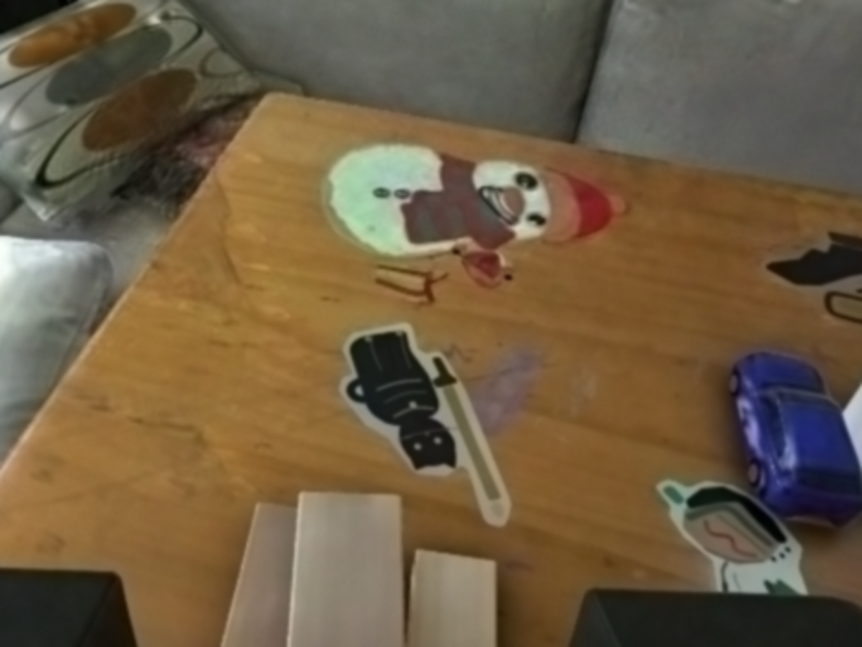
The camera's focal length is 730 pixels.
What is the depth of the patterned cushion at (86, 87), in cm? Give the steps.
Physical size: about 27.4 cm
Opposite edges: (41, 16), (135, 163)
Size in pixels = sqrt((135 - 41)^2 + (163 - 16)^2) = 174 px
Distance = focal length * physical size / size in pixels = 730 * 27.4 / 174 = 115.0 cm
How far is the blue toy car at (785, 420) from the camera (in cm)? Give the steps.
Physical size: about 6.7 cm
Opposite edges: (761, 352), (824, 527)
Size in pixels = sqrt((824 - 761)^2 + (527 - 352)^2) = 186 px
Distance = focal length * physical size / size in pixels = 730 * 6.7 / 186 = 26.3 cm
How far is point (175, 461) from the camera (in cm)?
26.1
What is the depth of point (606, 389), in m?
0.288
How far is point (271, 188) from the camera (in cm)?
37.4
